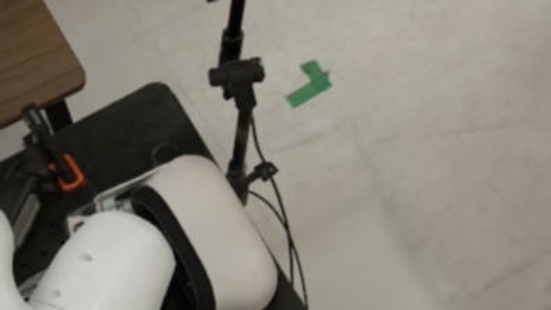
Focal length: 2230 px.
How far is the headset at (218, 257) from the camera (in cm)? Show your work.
Physical size ≈ 19.7 cm
Edges: (146, 172), (262, 309)
Apparent size = √((262 − 146)² + (309 − 172)²) = 180 px
Depth = focal length × physical size ÷ apparent size = 2230 × 19.7 ÷ 180 = 244.1 cm
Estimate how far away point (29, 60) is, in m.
2.643
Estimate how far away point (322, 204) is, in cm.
337.5
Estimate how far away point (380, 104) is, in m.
3.438
